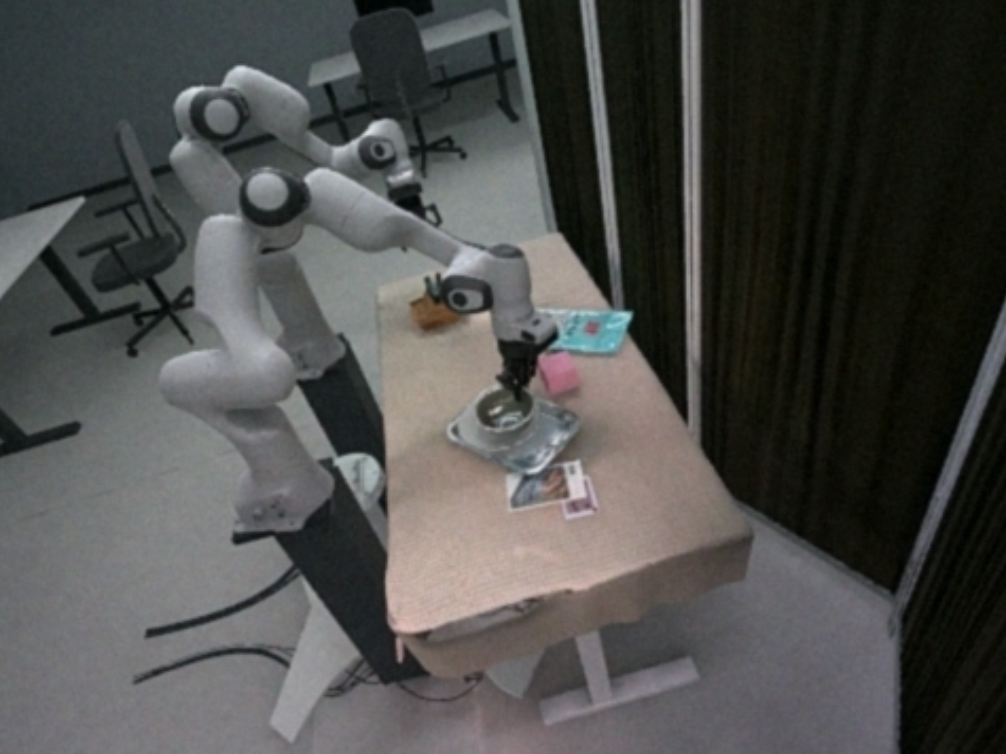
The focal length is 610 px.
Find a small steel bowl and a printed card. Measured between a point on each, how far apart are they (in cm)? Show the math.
Small steel bowl: pixel (513, 416), depth ~ 134.5 cm
Printed card: pixel (534, 490), depth ~ 118.6 cm
Difference in the image plane ~ 13.6 cm
Depth difference = 134.5 - 118.6 = 15.9 cm
Straight-line distance = sqrt(difference in the image plane**2 + depth difference**2) = sqrt(13.6**2 + 15.9**2) = 20.9 cm
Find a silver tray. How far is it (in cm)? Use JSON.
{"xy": [532, 447], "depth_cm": 127.1}
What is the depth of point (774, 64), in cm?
103.7
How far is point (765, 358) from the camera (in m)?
1.416
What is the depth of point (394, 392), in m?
1.522
